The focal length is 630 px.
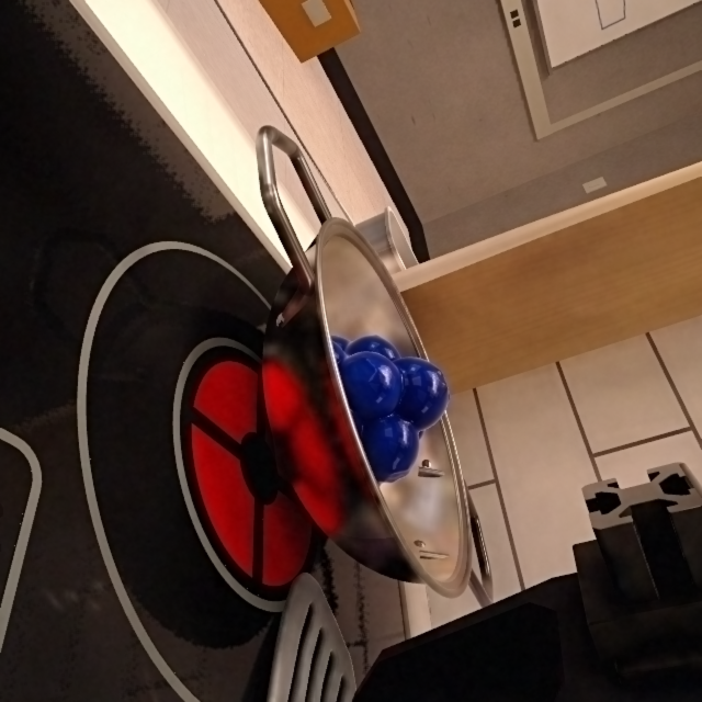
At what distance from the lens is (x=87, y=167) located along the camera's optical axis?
0.119 metres

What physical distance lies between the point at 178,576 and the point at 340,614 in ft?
0.209

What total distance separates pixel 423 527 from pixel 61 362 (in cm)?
11.8

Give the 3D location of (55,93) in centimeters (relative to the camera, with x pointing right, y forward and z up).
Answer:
(-5.5, 11.7, 4.8)

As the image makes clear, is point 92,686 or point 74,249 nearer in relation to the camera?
point 92,686

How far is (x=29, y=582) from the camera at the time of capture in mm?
78

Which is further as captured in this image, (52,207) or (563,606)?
(52,207)

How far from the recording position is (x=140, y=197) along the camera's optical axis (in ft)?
0.436

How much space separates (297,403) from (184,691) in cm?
5.3

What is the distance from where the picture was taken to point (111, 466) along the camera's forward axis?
9.8 centimetres

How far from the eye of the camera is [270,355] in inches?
5.34

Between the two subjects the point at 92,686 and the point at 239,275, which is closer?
the point at 92,686

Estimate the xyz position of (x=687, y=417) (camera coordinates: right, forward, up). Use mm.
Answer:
(125, 233, -25)

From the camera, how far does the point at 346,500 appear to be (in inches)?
4.86

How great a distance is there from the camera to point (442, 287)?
0.749 ft

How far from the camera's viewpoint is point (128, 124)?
0.138 metres

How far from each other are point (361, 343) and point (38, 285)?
84 mm
